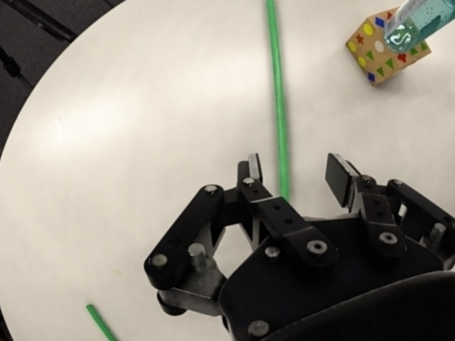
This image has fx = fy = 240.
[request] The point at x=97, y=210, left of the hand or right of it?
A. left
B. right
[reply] A
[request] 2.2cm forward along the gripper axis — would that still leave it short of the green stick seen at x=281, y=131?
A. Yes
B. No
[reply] A
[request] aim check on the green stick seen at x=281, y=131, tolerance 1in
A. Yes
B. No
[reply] A
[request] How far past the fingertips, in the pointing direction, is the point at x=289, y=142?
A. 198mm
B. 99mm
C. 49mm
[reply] C
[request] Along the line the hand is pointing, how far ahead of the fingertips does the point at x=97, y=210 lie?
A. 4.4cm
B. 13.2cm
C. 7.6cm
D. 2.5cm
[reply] D
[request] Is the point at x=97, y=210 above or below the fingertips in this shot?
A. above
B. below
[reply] B
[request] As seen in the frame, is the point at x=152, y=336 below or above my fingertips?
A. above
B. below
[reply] B
